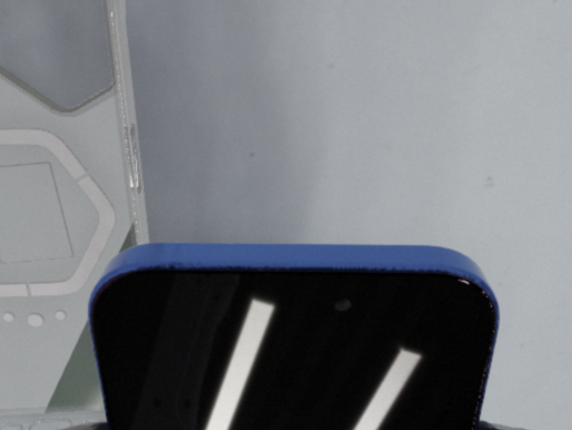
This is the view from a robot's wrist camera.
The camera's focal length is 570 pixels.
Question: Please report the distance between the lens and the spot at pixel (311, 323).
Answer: 98 millimeters or so.

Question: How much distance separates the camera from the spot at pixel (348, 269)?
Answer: Approximately 93 millimeters.

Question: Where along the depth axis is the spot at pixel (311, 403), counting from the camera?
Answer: Close to 107 millimeters.

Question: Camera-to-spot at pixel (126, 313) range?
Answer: The depth is 98 millimeters.

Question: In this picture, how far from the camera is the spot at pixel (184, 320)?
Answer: Somewhere near 98 millimeters.

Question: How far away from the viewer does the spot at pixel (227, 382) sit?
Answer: Approximately 105 millimeters.

